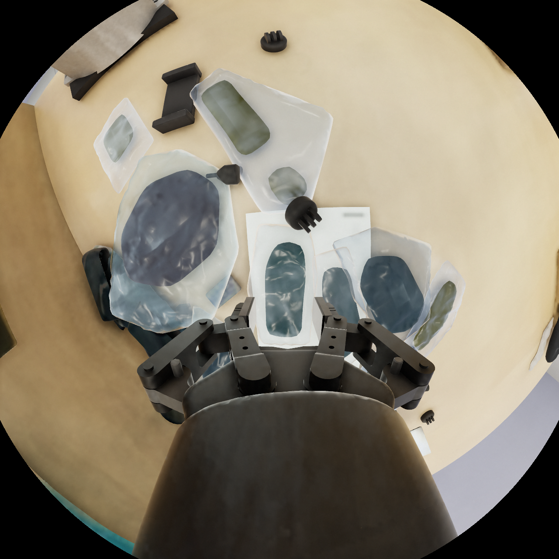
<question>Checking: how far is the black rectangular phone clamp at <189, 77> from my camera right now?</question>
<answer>The depth is 13.1 cm.</answer>
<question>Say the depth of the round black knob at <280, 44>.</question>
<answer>That's 11.9 cm.</answer>
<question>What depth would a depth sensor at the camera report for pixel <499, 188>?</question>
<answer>Pixel <499, 188> sits about 16.2 cm away.</answer>
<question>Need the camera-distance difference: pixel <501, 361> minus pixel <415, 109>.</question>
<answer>10.4 cm, approximately.</answer>
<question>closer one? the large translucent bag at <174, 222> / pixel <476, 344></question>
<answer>The large translucent bag at <174, 222>, by the look of it.</answer>
